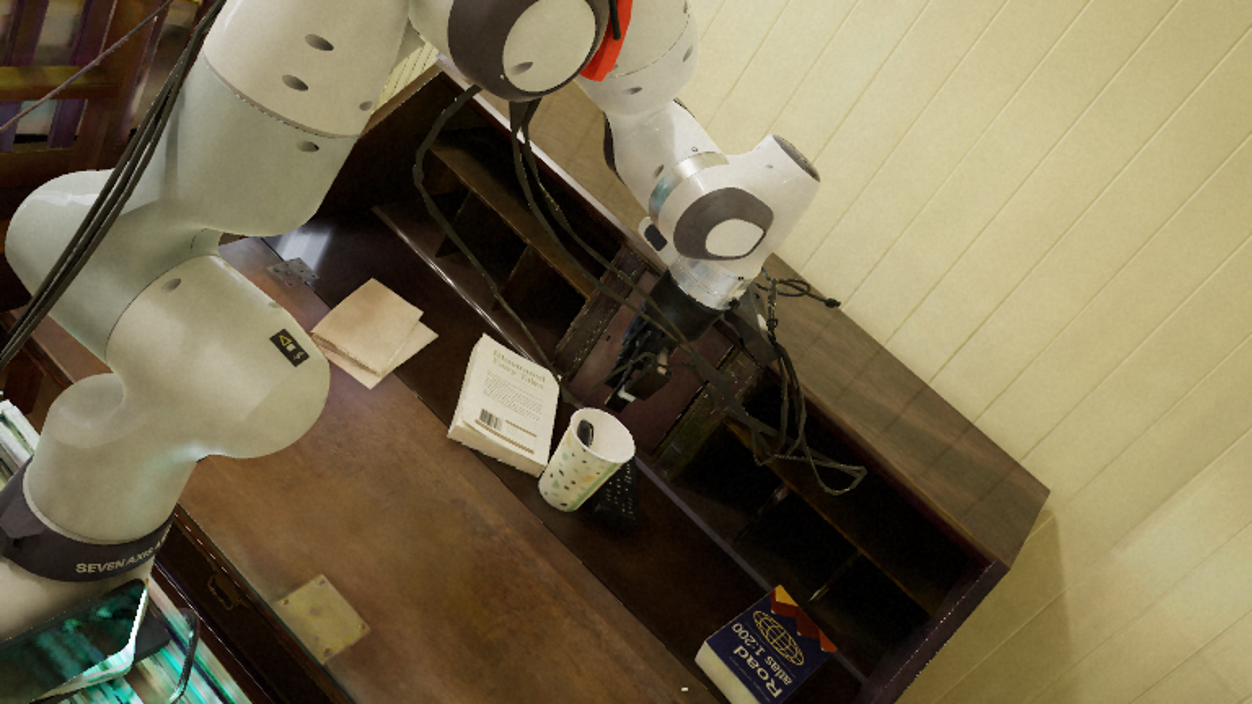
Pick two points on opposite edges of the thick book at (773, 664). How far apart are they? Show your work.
Actual size ≈ 11.2 cm
Edges: (733, 619), (798, 692)
Size in the image = √((798 − 733)² + (692 − 619)²) = 98 px
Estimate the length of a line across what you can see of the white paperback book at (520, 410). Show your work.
Actual size ≈ 13.0 cm
Edges: (462, 384), (554, 425)
Size in the image = √((554 − 462)² + (425 − 384)²) = 101 px
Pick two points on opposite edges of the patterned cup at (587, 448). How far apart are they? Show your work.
Actual size ≈ 13.1 cm
Edges: (541, 493), (618, 420)
Size in the image = √((618 − 541)² + (493 − 420)²) = 106 px
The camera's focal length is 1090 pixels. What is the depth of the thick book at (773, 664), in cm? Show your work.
Depth = focal length × actual size / size in the image = 1090 × 11.2 / 98 = 124.6 cm
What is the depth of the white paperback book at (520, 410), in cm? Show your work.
Depth = focal length × actual size / size in the image = 1090 × 13.0 / 101 = 140.3 cm
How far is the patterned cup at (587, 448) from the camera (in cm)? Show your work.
Depth = focal length × actual size / size in the image = 1090 × 13.1 / 106 = 134.7 cm
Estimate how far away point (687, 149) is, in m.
1.04
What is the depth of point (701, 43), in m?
1.62
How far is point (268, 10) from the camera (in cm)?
64.4
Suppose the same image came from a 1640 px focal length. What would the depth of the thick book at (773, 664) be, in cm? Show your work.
Depth = focal length × actual size / size in the image = 1640 × 11.2 / 98 = 187.4 cm
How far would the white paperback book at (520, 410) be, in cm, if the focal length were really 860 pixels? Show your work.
Depth = focal length × actual size / size in the image = 860 × 13.0 / 101 = 110.7 cm
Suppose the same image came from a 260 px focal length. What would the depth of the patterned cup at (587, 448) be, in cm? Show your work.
Depth = focal length × actual size / size in the image = 260 × 13.1 / 106 = 32.1 cm
